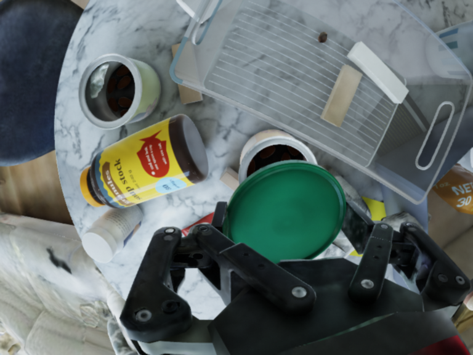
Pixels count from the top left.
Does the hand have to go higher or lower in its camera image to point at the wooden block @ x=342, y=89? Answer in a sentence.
Go up.
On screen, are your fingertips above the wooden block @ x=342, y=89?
No.
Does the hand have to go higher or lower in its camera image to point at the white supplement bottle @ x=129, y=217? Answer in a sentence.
Go down.
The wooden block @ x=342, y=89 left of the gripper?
no
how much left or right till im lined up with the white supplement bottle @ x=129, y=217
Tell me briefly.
Maybe 18.3 centimetres to the left.
